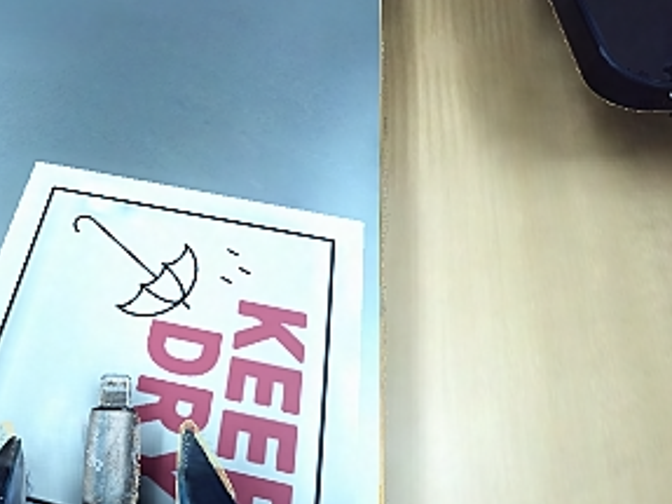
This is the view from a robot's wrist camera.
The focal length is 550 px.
how far past the surface at <90, 493> is the surface at <190, 277>, depth-wise
Round it. Use a full sentence.
Measured from the camera, the surface at <190, 277> sits behind the surface at <90, 493> by 3 centimeters.
Estimate the camera's range to the surface at <1, 502>. Round it. Use a full sentence.
Along the camera's viewing axis, the surface at <1, 502> is 7 centimeters out.
When you look at this picture and think about how far things are from the camera, which would you say is nearer, the surface at <394, 317> or the surface at <101, 263>? Use a full sentence.
From the camera's viewpoint, the closer of the surface at <394, 317> and the surface at <101, 263> is the surface at <101, 263>.
Of the surface at <593, 195> and the surface at <366, 127>, which is a longer way from the camera? Use a full sentence.
Of the surface at <593, 195> and the surface at <366, 127>, the one with the larger depth is the surface at <593, 195>.
how far is it the surface at <366, 127> to the surface at <190, 277>
Round it. Use a full sentence.
Going straight from the surface at <366, 127> to the surface at <190, 277> covers 7 centimeters.
Measure how far the surface at <593, 195> and the surface at <1, 502> are from each other. Round it. Use a full sentence.
From the surface at <593, 195> to the surface at <1, 502> it is 19 centimeters.
